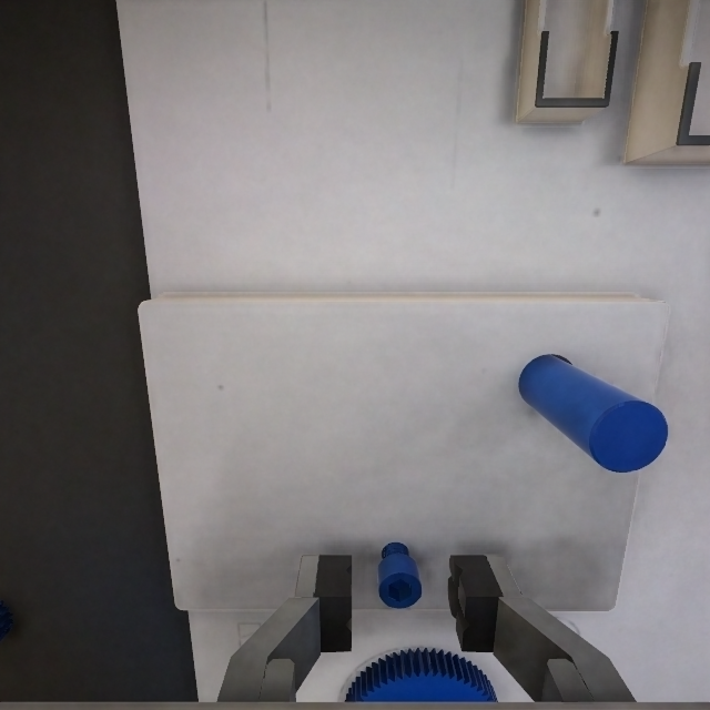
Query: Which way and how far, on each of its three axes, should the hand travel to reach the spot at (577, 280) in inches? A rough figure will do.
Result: right 2 inches, up 3 inches, forward 1 inch
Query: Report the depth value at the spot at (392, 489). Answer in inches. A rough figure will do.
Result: ~5 inches
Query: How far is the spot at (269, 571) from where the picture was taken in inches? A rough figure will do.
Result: ~5 inches
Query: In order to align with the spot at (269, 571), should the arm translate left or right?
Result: left
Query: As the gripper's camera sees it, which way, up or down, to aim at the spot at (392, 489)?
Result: up
